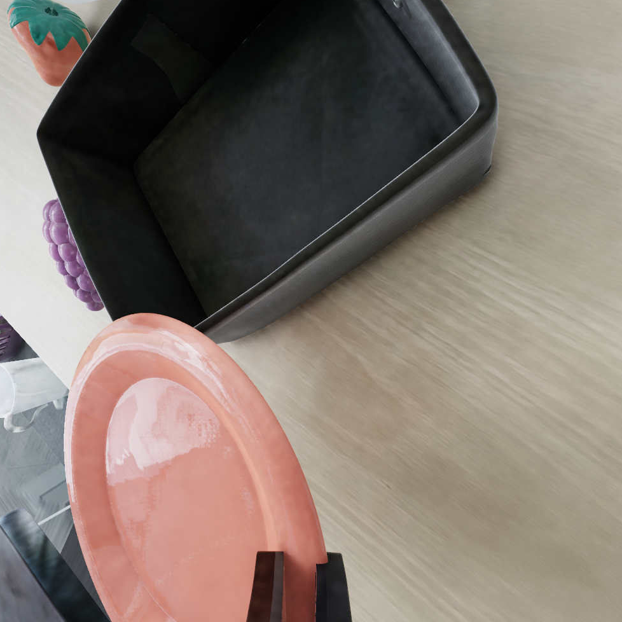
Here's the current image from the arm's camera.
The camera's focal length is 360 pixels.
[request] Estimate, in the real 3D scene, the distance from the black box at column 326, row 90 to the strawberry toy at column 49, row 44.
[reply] Around 18.9 centimetres.
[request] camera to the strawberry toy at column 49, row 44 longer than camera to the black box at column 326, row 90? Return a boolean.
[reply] True
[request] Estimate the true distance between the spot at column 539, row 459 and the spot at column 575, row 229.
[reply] Around 9.6 centimetres.
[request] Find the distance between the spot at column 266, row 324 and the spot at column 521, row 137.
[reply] Around 14.6 centimetres.
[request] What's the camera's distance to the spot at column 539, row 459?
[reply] Around 15.7 centimetres.
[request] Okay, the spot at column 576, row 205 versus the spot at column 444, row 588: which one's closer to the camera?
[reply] The spot at column 576, row 205.
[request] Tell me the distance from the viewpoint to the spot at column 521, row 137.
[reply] Around 14.8 centimetres.
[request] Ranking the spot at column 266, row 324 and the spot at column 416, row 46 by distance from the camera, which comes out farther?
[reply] The spot at column 266, row 324.
